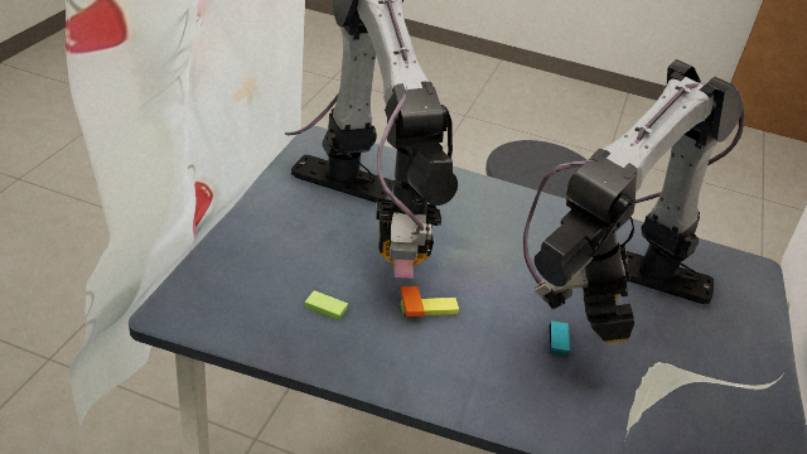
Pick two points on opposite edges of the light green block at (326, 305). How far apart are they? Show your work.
True size ≈ 6.6 cm
Edges: (307, 298), (345, 312)
Size in pixels = √((345 - 307)² + (312 - 298)²) = 40 px
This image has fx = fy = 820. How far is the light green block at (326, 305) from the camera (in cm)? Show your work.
Depth = focal length · true size / size in pixels = 820 · 6.6 / 40 = 135.3 cm
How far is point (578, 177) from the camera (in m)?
1.093
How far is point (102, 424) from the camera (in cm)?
199.7
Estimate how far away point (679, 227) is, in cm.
135.2
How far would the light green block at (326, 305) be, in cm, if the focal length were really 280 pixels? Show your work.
Depth = focal length · true size / size in pixels = 280 · 6.6 / 40 = 46.2 cm
